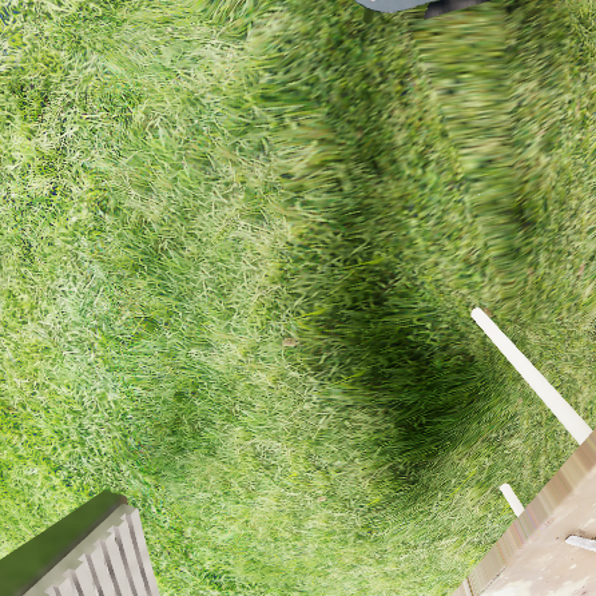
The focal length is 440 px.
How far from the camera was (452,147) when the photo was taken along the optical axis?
83.4 cm

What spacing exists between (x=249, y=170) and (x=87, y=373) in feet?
2.283

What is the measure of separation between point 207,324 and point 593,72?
3.570ft

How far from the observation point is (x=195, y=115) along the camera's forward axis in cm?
86.5

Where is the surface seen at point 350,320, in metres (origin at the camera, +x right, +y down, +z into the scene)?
(0.116, 0.049, 0.969)

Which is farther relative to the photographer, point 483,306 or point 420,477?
point 420,477

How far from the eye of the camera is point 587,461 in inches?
10.80

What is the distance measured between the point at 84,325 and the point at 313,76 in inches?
31.87

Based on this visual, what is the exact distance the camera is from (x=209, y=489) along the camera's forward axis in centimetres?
118.3

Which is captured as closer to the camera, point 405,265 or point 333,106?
point 333,106

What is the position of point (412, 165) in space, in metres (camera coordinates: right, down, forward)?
(0.234, -0.274, 0.851)

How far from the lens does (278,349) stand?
1.003 m

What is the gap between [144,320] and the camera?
3.306ft

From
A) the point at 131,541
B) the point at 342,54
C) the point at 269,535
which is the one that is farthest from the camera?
the point at 269,535

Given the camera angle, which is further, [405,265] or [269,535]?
[269,535]

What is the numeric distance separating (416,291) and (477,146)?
34.8 centimetres

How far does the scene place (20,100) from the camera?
85.7 centimetres

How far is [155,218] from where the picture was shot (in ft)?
3.041

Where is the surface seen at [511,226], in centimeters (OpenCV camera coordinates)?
(47.4, -15.2, 88.3)

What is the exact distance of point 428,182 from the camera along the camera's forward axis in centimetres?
86.0

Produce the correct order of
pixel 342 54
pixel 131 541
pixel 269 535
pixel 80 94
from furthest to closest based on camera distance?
1. pixel 269 535
2. pixel 80 94
3. pixel 342 54
4. pixel 131 541

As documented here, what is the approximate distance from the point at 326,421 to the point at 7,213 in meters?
0.973

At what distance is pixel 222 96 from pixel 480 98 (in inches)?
21.74
